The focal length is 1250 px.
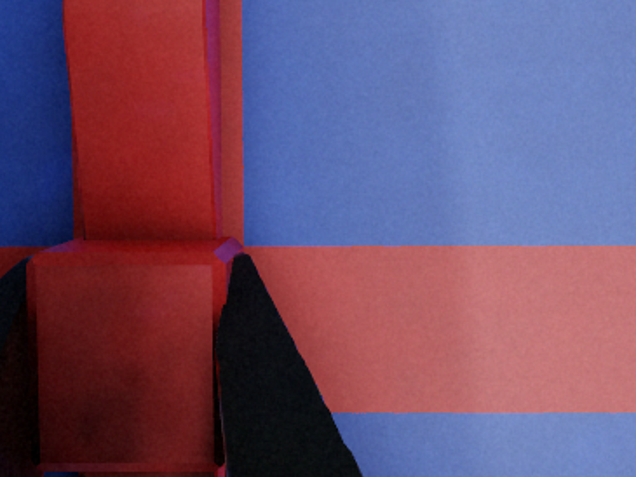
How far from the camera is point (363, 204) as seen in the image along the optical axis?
11.7 centimetres

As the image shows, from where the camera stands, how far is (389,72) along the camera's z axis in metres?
0.116

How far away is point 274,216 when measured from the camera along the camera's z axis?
0.385 ft

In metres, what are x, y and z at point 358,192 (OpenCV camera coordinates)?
(0.004, -0.004, 0.117)

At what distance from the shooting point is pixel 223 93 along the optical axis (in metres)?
0.116

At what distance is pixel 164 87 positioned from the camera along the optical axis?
0.107m

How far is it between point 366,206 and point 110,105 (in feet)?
0.084

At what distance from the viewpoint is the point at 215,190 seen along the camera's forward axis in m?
0.111

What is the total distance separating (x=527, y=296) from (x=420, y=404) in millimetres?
14

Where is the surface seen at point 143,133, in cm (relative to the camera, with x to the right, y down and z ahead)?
(-1.5, -0.9, 10.8)

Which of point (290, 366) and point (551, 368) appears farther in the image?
point (551, 368)

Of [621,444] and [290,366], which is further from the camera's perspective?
[621,444]

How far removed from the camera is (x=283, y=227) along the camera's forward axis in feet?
0.385

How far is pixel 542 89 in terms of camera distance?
11.6cm

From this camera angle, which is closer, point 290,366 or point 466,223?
point 290,366

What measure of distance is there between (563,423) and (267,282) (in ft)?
0.103

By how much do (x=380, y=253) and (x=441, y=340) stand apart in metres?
0.010

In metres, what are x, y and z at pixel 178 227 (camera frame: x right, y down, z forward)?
(-0.012, -0.001, 0.112)

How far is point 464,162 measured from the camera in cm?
11.6
